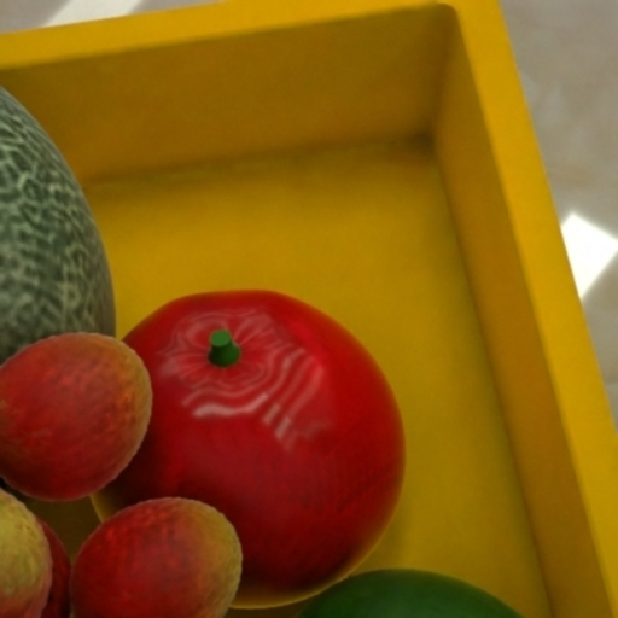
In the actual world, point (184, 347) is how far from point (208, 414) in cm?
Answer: 2.1 centimeters
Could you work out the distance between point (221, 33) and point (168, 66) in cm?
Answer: 1.8 centimeters
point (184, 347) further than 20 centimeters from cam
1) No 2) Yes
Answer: 2
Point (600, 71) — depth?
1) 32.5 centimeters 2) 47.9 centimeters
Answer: 2
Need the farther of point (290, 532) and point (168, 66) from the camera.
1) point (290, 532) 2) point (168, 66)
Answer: 2
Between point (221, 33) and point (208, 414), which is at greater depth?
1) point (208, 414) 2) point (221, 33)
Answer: 2
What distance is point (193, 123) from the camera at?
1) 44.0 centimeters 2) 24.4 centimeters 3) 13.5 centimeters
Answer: 1
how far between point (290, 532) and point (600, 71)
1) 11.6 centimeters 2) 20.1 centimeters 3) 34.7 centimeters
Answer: 2
